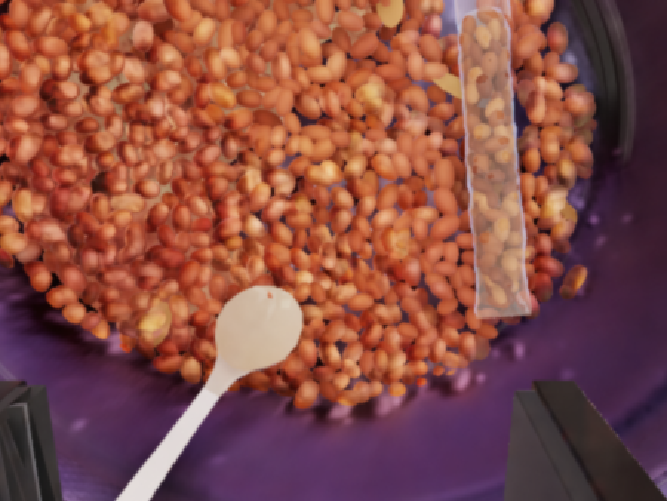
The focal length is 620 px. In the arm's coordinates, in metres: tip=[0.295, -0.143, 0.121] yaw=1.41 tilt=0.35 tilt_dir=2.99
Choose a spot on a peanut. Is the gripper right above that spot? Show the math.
Peanut: at (156, 15)
Going straight down, the gripper lands at: (328, 362)
Error right in the picture: about -0.067 m
Error up in the picture: about 0.138 m
Picture right, in the arm's axes = (cos(yaw), sin(yaw)) = (cos(1.41), sin(1.41)) = (0.160, 0.987)
Picture up, in the arm's axes = (-sin(yaw), cos(yaw)) = (-0.987, 0.160)
Move = error right * picture right + error up * picture up = -0.067 * (0.160, 0.987) + 0.138 * (-0.987, 0.160) = (-0.147, -0.044) m
Target = tip + move = (0.295, -0.143) + (-0.147, -0.044) = (0.148, -0.187) m
Length of the move = sqrt((-0.147)^2 + (-0.044)^2) = 0.153 m
Lined up (within 0.02 m)? 0.153 >= 0.02, so no
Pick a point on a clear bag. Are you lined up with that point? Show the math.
Clear bag: at (500, 220)
Going straight down, the gripper lands at: (328, 362)
Error right in the picture: about 0.070 m
Error up in the picture: about 0.059 m
Picture right, in the arm's axes = (cos(yaw), sin(yaw)) = (cos(1.41), sin(1.41)) = (0.160, 0.987)
Picture up, in the arm's axes = (-sin(yaw), cos(yaw)) = (-0.987, 0.160)
Move = error right * picture right + error up * picture up = 0.070 * (0.160, 0.987) + 0.059 * (-0.987, 0.160) = (-0.047, 0.079) m
Target = tip + move = (0.295, -0.143) + (-0.047, 0.079) = (0.248, -0.064) m
Length of the move = sqrt((-0.047)^2 + 0.079^2) = 0.092 m
Lined up (within 0.02 m)? 0.092 >= 0.02, so no
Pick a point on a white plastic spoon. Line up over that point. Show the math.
White plastic spoon: at (269, 332)
Going straight down, the gripper lands at: (328, 362)
Error right in the picture: about -0.024 m
Error up in the picture: about 0.012 m
Picture right, in the arm's axes = (cos(yaw), sin(yaw)) = (cos(1.41), sin(1.41)) = (0.160, 0.987)
Picture up, in the arm's axes = (-sin(yaw), cos(yaw)) = (-0.987, 0.160)
Move = error right * picture right + error up * picture up = -0.024 * (0.160, 0.987) + 0.012 * (-0.987, 0.160) = (-0.016, -0.022) m
Target = tip + move = (0.295, -0.143) + (-0.016, -0.022) = (0.279, -0.165) m
Length of the move = sqrt((-0.016)^2 + (-0.022)^2) = 0.027 m
Lined up already (within 0.02 m)? 0.027 >= 0.02, so no
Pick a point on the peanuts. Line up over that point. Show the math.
Peanuts: at (85, 186)
Going straight down, the gripper lands at: (328, 362)
Error right in the picture: about -0.095 m
Error up in the picture: about 0.071 m
Picture right, in the arm's axes = (cos(yaw), sin(yaw)) = (cos(1.41), sin(1.41)) = (0.160, 0.987)
Picture up, in the arm's axes = (-sin(yaw), cos(yaw)) = (-0.987, 0.160)
Move = error right * picture right + error up * picture up = -0.095 * (0.160, 0.987) + 0.071 * (-0.987, 0.160) = (-0.085, -0.082) m
Target = tip + move = (0.295, -0.143) + (-0.085, -0.082) = (0.210, -0.225) m
Length of the move = sqrt((-0.085)^2 + (-0.082)^2) = 0.118 m
Lined up already (within 0.02 m)? 0.118 >= 0.02, so no
